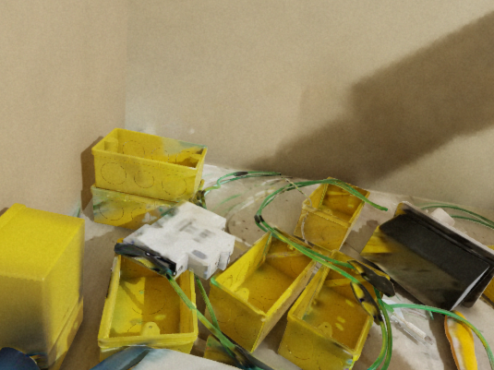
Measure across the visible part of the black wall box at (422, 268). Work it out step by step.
Physical span ≈ 8.1 cm
Endpoints: (406, 290), (454, 228)
Span in the image = √((454 - 406)² + (290 - 228)²) = 78 px
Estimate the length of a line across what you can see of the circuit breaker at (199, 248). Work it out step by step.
Physical span ≈ 7.3 cm
Endpoints: (158, 219), (226, 267)
Span in the image = √((226 - 158)² + (267 - 219)²) = 83 px
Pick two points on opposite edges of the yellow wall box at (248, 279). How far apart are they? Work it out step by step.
Physical span ≈ 6.6 cm
Endpoints: (228, 263), (286, 309)
Span in the image = √((286 - 228)² + (309 - 263)²) = 74 px
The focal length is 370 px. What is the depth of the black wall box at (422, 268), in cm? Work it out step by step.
Distance = focal length × physical span / span in the image = 370 × 8.1 / 78 = 38.4 cm
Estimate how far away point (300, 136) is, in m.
0.547
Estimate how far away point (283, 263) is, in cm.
37.1
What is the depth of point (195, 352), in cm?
28.0
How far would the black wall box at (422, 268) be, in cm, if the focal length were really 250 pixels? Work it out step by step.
Distance = focal length × physical span / span in the image = 250 × 8.1 / 78 = 26.0 cm
